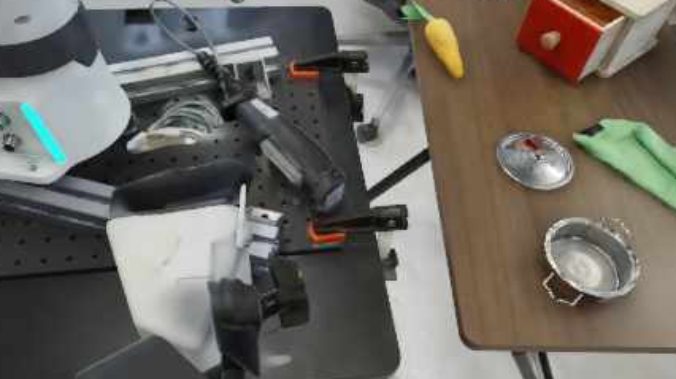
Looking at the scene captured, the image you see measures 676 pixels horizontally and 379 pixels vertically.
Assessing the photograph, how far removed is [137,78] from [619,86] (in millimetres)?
686

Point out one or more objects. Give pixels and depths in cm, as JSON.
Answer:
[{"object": "plush carrot", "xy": [438, 27], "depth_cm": 82.0}, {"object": "steel pot lid", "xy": [518, 160], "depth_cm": 70.5}]

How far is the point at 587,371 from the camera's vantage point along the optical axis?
1.282m

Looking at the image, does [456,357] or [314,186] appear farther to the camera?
[456,357]

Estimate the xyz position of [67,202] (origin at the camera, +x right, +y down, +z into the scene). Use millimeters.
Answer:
(-275, 13, 550)

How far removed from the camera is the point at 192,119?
689 mm

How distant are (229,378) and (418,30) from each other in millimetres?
691

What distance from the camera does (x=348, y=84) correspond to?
30.62 inches

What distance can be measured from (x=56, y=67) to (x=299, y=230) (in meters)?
0.283

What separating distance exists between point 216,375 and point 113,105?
0.358 m

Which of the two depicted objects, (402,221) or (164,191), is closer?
(164,191)

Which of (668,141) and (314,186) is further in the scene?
(668,141)

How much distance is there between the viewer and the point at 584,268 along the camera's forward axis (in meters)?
0.612

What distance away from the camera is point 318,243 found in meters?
0.587

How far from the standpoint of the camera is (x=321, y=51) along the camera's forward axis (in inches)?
31.86

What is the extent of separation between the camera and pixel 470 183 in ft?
2.230

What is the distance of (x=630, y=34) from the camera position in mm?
783

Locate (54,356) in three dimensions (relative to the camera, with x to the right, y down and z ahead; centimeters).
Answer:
(-26.5, 15.6, 50.3)
